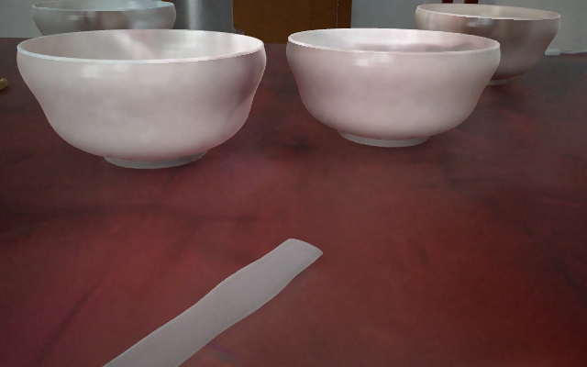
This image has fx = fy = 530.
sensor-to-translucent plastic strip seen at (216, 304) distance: 15.4 centimeters
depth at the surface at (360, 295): 17.0 centimeters
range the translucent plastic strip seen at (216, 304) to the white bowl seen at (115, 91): 11.1 centimeters
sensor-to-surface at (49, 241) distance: 20.0 centimeters
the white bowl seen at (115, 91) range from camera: 21.9 centimeters
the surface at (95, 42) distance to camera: 30.9 centimeters
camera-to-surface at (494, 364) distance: 14.2 centimeters
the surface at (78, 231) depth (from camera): 20.7 centimeters
